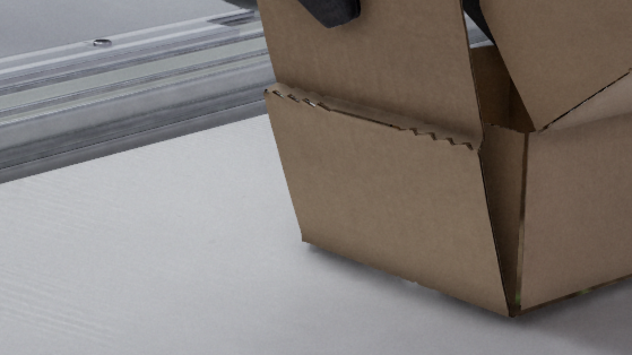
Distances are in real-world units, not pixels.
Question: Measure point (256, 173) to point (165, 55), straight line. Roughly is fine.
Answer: Point (256, 173) and point (165, 55) sit about 0.17 m from each other.

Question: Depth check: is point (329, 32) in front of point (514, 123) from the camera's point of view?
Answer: Yes.

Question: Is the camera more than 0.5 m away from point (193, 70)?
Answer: Yes.

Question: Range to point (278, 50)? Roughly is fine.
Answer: From where the picture was taken, point (278, 50) is about 0.59 m away.

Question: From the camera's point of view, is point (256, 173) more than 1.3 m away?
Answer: No.

